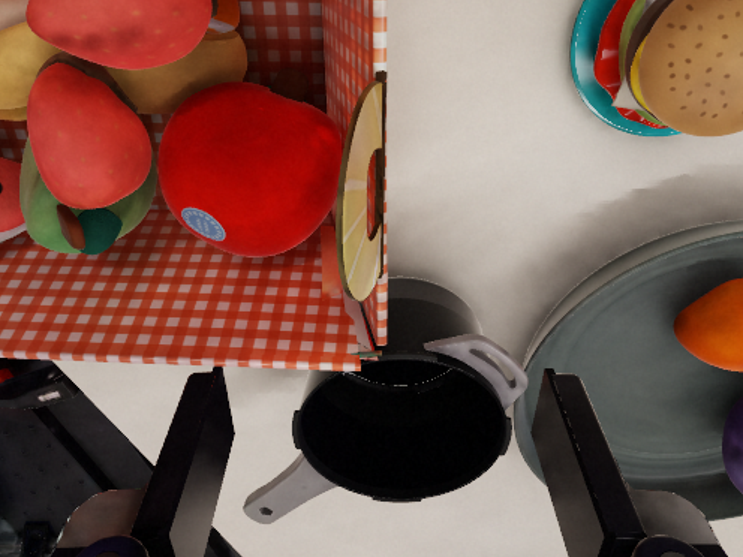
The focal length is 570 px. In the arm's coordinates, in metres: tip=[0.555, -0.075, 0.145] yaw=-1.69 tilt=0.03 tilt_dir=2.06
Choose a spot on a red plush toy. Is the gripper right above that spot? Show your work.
Red plush toy: at (234, 144)
Going straight down, the gripper lands at: (385, 194)
Error right in the image ~ -0.061 m
Error up in the image ~ 0.010 m
Image right, in the arm's axes = (cos(yaw), sin(yaw)) = (cos(-1.69), sin(-1.69)) = (-0.119, -0.993)
Image up, in the arm's axes = (-sin(yaw), cos(yaw)) = (0.993, -0.119)
Move = error right * image right + error up * image up = -0.061 * (-0.119, -0.993) + 0.010 * (0.993, -0.119) = (0.017, 0.059) m
Target = tip + move = (0.555, -0.075) + (0.017, 0.059) = (0.572, -0.016) m
Length of the move = sqrt(0.017**2 + 0.059**2) = 0.061 m
Lined up (within 0.02 m)? 0.061 >= 0.02, so no
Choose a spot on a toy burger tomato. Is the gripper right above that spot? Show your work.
Toy burger tomato: at (613, 81)
Going straight down, the gripper lands at: (385, 194)
Error right in the image ~ 0.106 m
Error up in the image ~ 0.022 m
Image right, in the arm's axes = (cos(yaw), sin(yaw)) = (cos(-1.69), sin(-1.69)) = (-0.119, -0.993)
Image up, in the arm's axes = (-sin(yaw), cos(yaw)) = (0.993, -0.119)
Move = error right * image right + error up * image up = 0.106 * (-0.119, -0.993) + 0.022 * (0.993, -0.119) = (0.009, -0.108) m
Target = tip + move = (0.555, -0.075) + (0.009, -0.108) = (0.564, -0.183) m
Length of the move = sqrt(0.009**2 + (-0.108)**2) = 0.108 m
Lined up (within 0.02 m)? 0.108 >= 0.02, so no
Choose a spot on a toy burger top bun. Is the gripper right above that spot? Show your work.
Toy burger top bun: at (737, 41)
Going straight down, the gripper lands at: (385, 194)
Error right in the image ~ 0.130 m
Error up in the image ~ 0.051 m
Image right, in the arm's axes = (cos(yaw), sin(yaw)) = (cos(-1.69), sin(-1.69)) = (-0.119, -0.993)
Image up, in the arm's axes = (-sin(yaw), cos(yaw)) = (0.993, -0.119)
Move = error right * image right + error up * image up = 0.130 * (-0.119, -0.993) + 0.051 * (0.993, -0.119) = (0.035, -0.135) m
Target = tip + move = (0.555, -0.075) + (0.035, -0.135) = (0.590, -0.210) m
Length of the move = sqrt(0.035**2 + (-0.135)**2) = 0.139 m
Lined up (within 0.02 m)? 0.139 >= 0.02, so no
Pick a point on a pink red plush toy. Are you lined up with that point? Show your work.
Pink red plush toy: at (101, 26)
Going straight down, the gripper lands at: (385, 194)
Error right in the image ~ -0.091 m
Error up in the image ~ 0.062 m
Image right, in the arm's axes = (cos(yaw), sin(yaw)) = (cos(-1.69), sin(-1.69)) = (-0.119, -0.993)
Image up, in the arm's axes = (-sin(yaw), cos(yaw)) = (0.993, -0.119)
Move = error right * image right + error up * image up = -0.091 * (-0.119, -0.993) + 0.062 * (0.993, -0.119) = (0.072, 0.083) m
Target = tip + move = (0.555, -0.075) + (0.072, 0.083) = (0.627, 0.008) m
Length of the move = sqrt(0.072**2 + 0.083**2) = 0.110 m
Lined up (within 0.02 m)? 0.110 >= 0.02, so no
